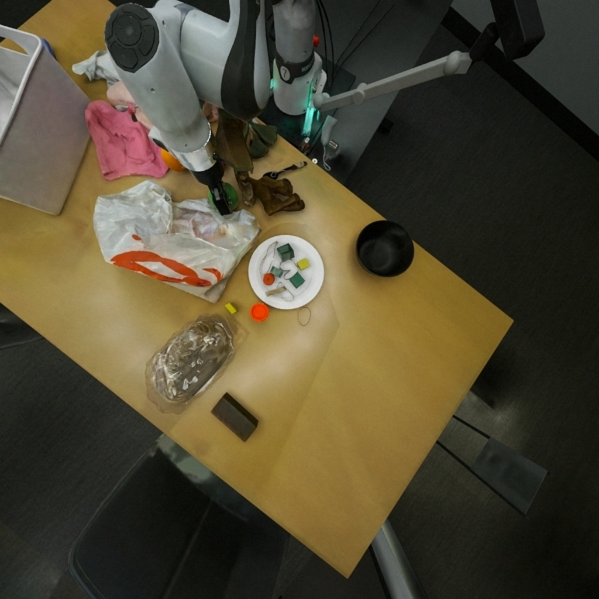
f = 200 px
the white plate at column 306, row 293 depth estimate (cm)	59.4
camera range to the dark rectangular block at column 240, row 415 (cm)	53.8
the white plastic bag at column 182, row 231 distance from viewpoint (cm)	59.6
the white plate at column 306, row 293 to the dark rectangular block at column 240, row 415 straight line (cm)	38.6
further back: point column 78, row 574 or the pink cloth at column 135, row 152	pink cloth at column 135, row 152
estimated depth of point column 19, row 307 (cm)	55.3
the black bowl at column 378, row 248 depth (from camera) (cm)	63.1
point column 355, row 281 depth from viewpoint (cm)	62.2
